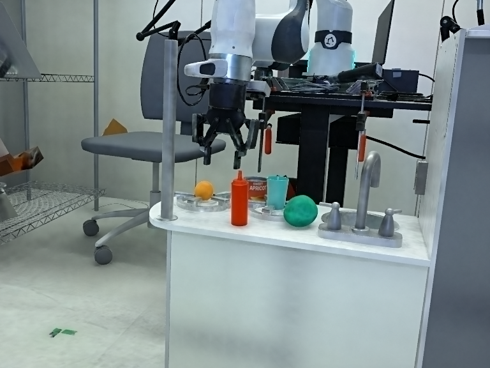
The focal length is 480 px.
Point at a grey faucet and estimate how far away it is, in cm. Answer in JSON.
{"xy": [371, 168], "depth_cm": 88.9}
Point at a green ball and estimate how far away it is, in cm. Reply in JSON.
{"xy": [297, 209], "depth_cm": 95.2}
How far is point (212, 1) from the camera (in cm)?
253.9
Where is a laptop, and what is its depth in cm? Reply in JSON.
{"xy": [382, 20], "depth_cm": 192.4}
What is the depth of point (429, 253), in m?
0.853
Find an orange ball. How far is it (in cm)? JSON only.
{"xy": [205, 193], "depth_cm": 108.6}
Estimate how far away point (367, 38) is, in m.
2.404
